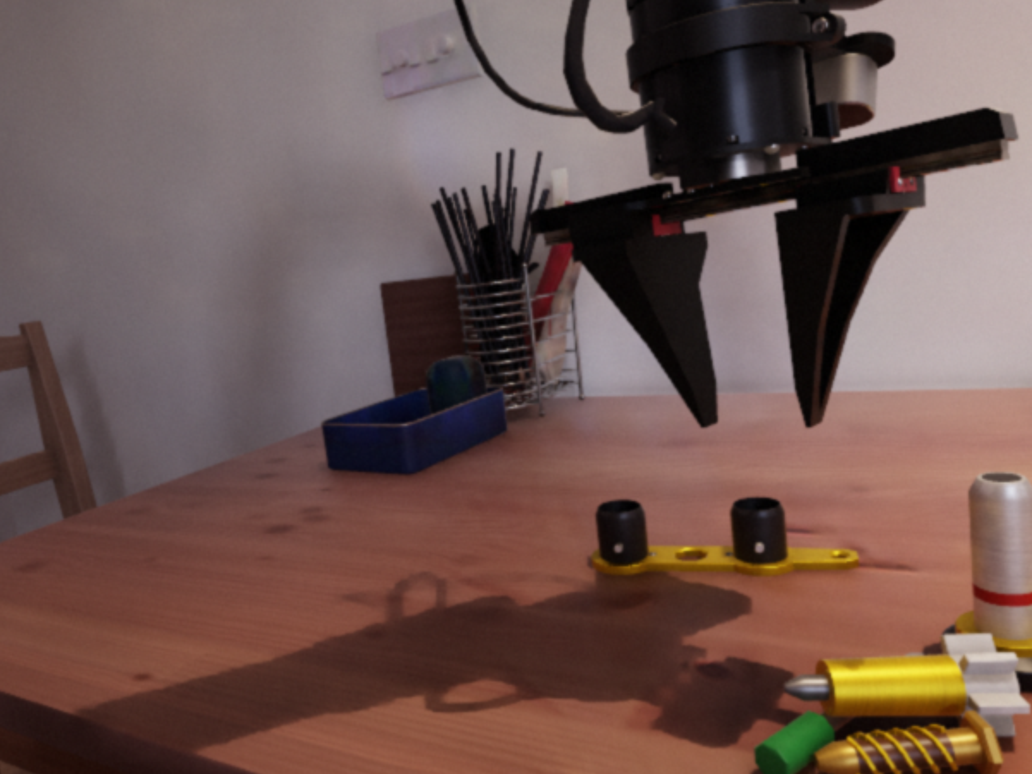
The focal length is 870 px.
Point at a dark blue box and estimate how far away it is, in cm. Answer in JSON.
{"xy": [351, 448], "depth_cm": 80.2}
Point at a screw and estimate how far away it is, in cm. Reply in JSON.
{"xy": [928, 745], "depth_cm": 28.2}
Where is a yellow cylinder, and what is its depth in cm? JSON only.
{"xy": [945, 694], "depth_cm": 29.8}
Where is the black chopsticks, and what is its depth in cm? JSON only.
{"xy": [498, 210], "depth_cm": 92.1}
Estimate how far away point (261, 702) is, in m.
0.396
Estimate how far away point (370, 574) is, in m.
0.541
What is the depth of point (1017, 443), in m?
0.628
